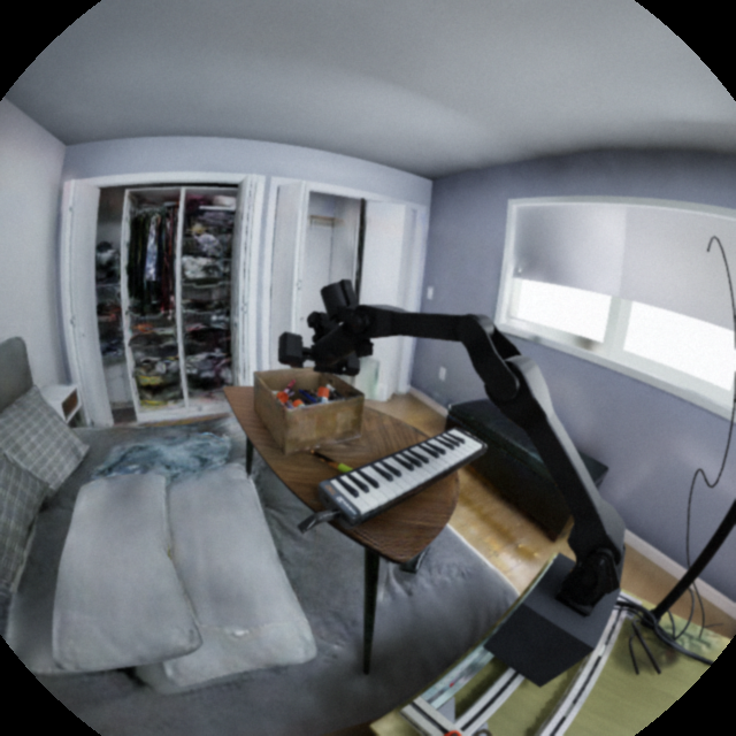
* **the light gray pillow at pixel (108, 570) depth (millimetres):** 396
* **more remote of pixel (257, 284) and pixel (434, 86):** pixel (257, 284)
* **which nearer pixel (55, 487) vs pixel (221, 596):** pixel (221, 596)
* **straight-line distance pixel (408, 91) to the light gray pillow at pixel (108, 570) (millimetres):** 2269
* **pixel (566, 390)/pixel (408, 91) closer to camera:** pixel (408, 91)
